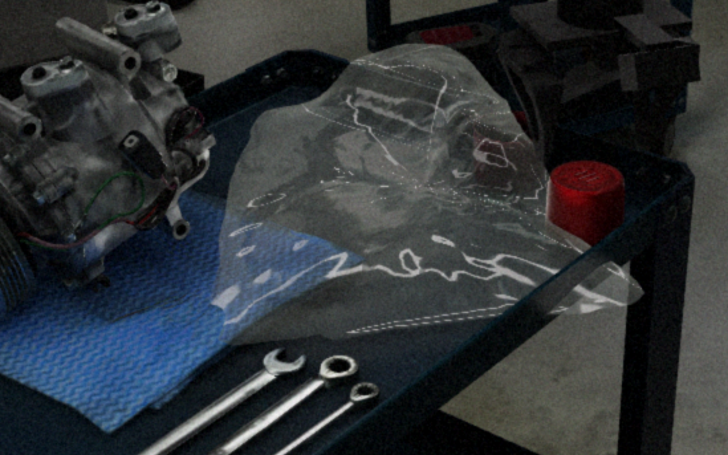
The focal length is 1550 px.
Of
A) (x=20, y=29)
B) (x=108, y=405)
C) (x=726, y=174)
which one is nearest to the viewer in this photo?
(x=108, y=405)

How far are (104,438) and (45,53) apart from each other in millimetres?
532

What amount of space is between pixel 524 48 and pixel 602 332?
140.6 centimetres

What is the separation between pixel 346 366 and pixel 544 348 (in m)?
1.43

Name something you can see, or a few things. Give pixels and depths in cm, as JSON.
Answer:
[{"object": "silver combination wrench", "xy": [194, 425], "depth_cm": 90.2}, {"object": "small silver ring wrench", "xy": [364, 401], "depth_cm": 91.6}, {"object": "clear plastic bag", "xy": [365, 211], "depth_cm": 108.7}, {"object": "silver metal compressor", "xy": [73, 135], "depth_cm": 97.2}]

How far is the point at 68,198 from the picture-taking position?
0.97 metres

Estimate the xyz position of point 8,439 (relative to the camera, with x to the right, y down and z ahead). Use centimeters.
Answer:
(-20.5, 12.3, 90.5)

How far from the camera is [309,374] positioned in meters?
0.95

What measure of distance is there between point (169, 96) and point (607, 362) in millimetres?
1421

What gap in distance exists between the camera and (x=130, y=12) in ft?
3.23

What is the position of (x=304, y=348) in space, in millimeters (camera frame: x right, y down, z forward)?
(-38, 76, 980)

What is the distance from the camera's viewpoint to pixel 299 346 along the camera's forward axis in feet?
3.22

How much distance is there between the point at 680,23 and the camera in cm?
100.1

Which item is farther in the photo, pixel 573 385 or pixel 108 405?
pixel 573 385

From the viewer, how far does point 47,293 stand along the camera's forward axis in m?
1.03

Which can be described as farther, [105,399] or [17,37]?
[17,37]

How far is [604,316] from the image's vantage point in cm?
242.0

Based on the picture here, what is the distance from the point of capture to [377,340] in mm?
986
